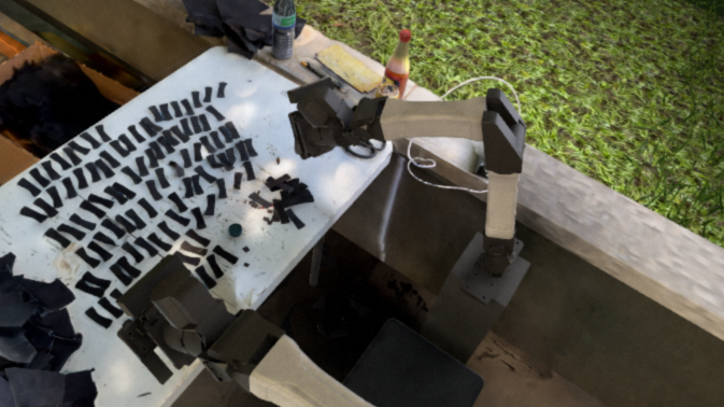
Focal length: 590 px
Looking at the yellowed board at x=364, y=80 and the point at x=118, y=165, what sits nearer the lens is the point at x=118, y=165.
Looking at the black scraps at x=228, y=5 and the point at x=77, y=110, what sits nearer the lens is the black scraps at x=228, y=5.
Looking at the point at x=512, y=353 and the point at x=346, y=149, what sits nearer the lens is the point at x=346, y=149.
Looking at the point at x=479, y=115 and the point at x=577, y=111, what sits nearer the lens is the point at x=479, y=115.
